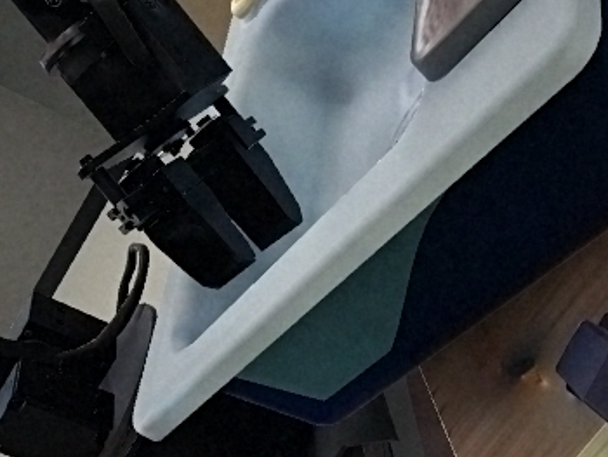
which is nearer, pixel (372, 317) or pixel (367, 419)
pixel (372, 317)
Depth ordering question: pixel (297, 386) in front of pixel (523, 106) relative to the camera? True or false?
false
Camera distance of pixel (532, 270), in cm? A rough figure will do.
around 38 cm
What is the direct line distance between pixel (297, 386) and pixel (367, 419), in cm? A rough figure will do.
around 8 cm
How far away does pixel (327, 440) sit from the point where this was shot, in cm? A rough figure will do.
around 54 cm
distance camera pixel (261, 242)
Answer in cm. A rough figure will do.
around 47 cm
